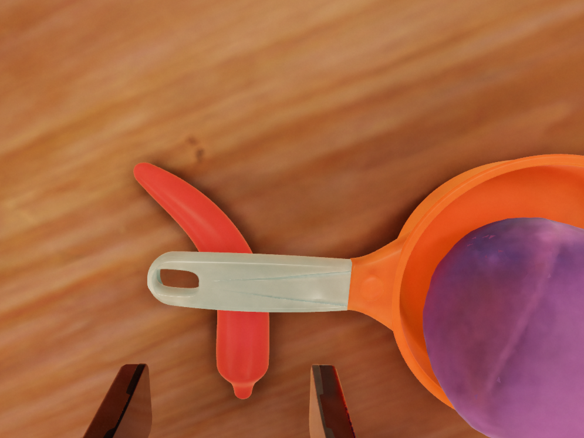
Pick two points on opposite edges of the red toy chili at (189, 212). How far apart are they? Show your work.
True size: about 1.3 cm
Opposite edges: (177, 223), (207, 197)
Size in the image = sqrt((207 - 177)^2 + (223 - 197)^2) = 40 px
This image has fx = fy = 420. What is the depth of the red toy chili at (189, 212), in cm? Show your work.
Depth = focal length * true size / size in the image = 420 * 1.3 / 40 = 13.7 cm
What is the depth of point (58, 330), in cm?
16.6
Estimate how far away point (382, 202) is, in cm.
15.5
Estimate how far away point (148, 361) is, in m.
0.169
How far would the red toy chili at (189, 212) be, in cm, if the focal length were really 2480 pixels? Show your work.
Depth = focal length * true size / size in the image = 2480 * 1.3 / 40 = 80.6 cm
